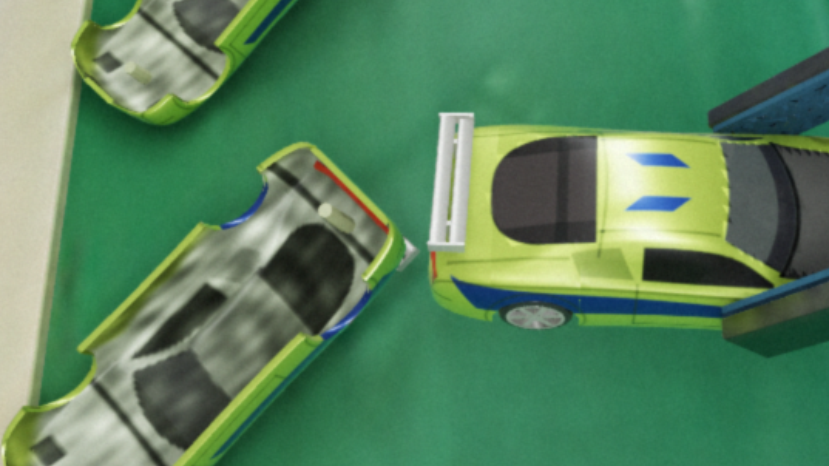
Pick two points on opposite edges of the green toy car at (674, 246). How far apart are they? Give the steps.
True span ≈ 5.3 cm
Opposite edges: (670, 326), (682, 132)
Span in pixels = √((682 - 670)² + (326 - 132)²) = 194 px
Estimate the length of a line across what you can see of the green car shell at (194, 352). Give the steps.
True span ≈ 5.6 cm
Opposite edges: (132, 293), (259, 415)
Span in pixels = √((259 - 132)² + (415 - 293)²) = 176 px
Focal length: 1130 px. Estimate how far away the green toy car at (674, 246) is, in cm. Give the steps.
Depth = focal length × true span / span in pixels = 1130 × 5.3 / 194 = 30.9 cm
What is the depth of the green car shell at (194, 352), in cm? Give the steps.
Depth = focal length × true span / span in pixels = 1130 × 5.6 / 176 = 36.0 cm
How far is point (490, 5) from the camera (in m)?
0.46
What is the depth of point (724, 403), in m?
0.37
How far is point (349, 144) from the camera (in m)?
0.42
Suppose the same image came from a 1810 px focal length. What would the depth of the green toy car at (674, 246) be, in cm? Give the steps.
Depth = focal length × true span / span in pixels = 1810 × 5.3 / 194 = 49.4 cm
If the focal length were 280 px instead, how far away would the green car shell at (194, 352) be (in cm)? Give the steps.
Depth = focal length × true span / span in pixels = 280 × 5.6 / 176 = 8.9 cm
